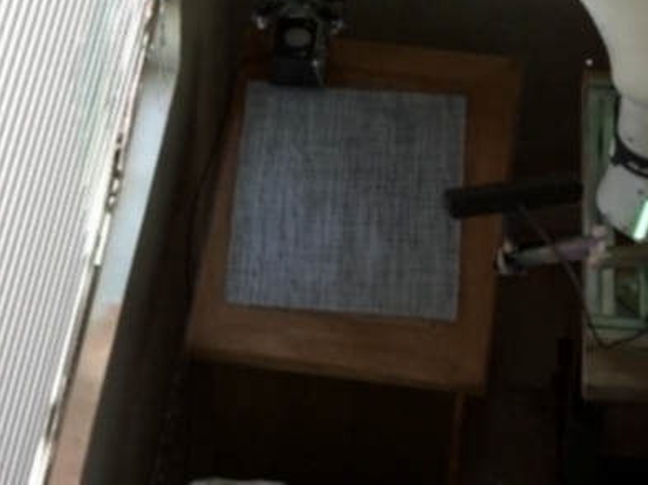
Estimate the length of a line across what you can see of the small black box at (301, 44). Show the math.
Actual span ≈ 11.0 cm
Opposite edges: (298, 87), (304, 18)
Apparent span = √((304 - 298)² + (87 - 18)²) = 69 px
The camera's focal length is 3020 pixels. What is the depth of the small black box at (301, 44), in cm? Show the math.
Distance = focal length × actual span / apparent span = 3020 × 11.0 / 69 = 481.4 cm
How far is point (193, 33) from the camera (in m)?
4.600
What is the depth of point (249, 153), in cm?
450.6
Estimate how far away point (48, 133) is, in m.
3.636
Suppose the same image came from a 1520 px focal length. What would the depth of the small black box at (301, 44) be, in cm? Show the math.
Distance = focal length × actual span / apparent span = 1520 × 11.0 / 69 = 242.3 cm
